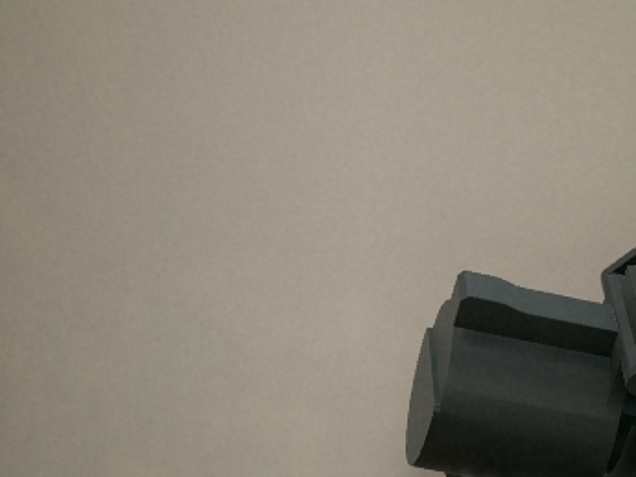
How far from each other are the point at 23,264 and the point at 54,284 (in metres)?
0.01

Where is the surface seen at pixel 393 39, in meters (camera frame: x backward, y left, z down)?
(-0.873, -0.029, -0.075)

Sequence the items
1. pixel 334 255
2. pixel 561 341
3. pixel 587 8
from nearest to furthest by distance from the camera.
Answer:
pixel 561 341 → pixel 587 8 → pixel 334 255

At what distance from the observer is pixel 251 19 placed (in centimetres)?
87.6

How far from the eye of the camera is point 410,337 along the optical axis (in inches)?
36.54

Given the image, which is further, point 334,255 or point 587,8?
point 334,255

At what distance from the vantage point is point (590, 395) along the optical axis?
745 mm

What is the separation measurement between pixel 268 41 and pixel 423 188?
84 millimetres

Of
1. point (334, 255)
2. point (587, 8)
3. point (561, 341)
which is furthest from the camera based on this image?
point (334, 255)

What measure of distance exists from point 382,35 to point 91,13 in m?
0.11

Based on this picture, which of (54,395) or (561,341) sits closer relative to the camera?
(561,341)

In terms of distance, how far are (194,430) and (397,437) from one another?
85 millimetres

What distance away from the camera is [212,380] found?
3.110 feet

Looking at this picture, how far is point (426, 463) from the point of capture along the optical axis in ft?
2.48

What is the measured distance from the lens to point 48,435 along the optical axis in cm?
96.9

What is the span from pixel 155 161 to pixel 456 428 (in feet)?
0.71

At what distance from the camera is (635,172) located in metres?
0.89

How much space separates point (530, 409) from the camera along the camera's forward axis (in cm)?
74.2

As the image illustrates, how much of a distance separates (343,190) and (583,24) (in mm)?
116

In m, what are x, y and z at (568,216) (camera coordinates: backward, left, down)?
(-0.896, -0.097, -0.009)

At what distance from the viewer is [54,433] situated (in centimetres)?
96.9

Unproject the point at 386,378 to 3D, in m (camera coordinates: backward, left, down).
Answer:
(-0.938, -0.028, 0.057)
